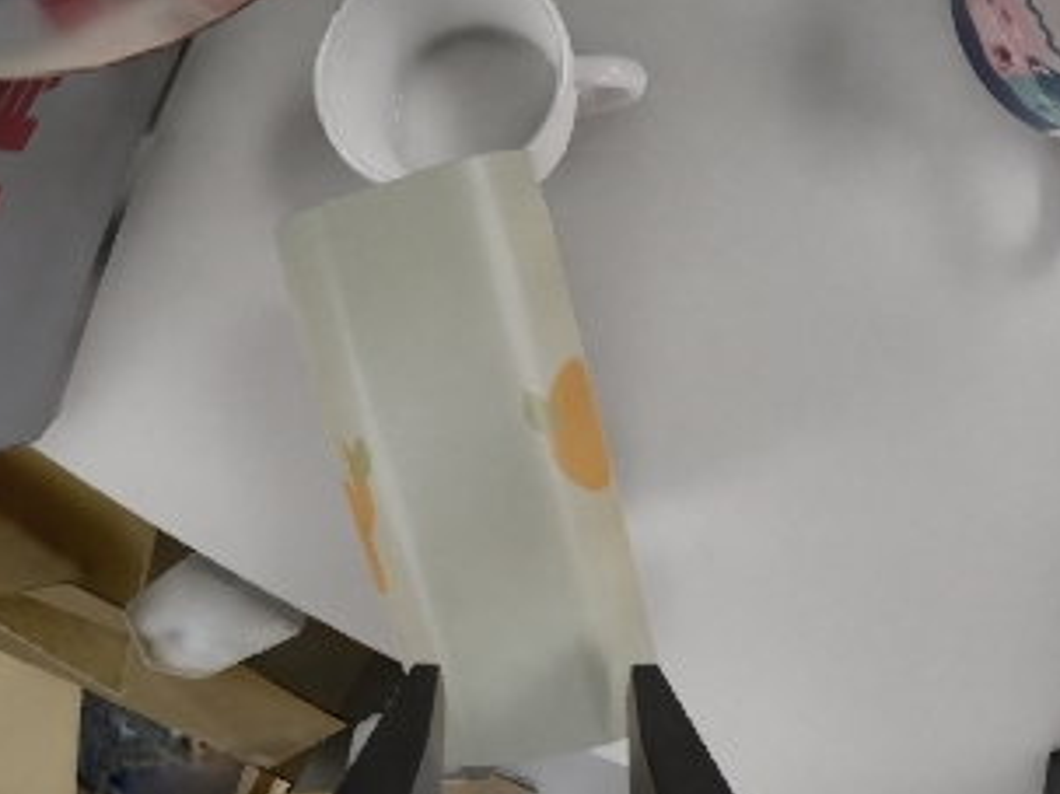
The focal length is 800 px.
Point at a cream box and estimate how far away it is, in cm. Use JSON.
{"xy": [474, 477], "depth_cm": 12.5}
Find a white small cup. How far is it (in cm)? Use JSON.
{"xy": [400, 43], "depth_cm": 20.2}
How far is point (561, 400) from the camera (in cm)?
12.4
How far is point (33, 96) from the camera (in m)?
0.125
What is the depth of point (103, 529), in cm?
68.2
